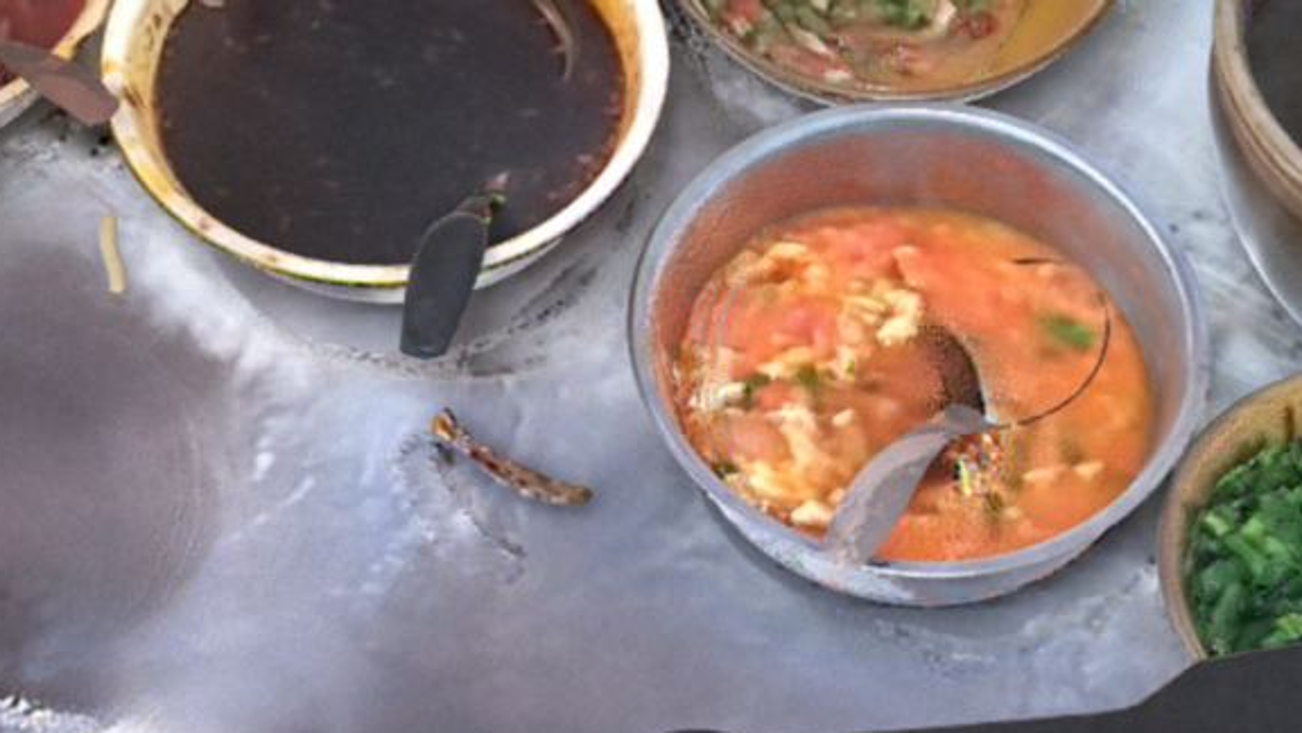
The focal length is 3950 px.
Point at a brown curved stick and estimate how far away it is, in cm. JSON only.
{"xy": [505, 476], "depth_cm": 160.0}
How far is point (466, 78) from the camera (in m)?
1.655
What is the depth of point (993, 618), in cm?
159.1
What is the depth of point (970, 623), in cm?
159.0
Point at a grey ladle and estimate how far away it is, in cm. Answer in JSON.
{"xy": [898, 478], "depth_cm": 153.7}
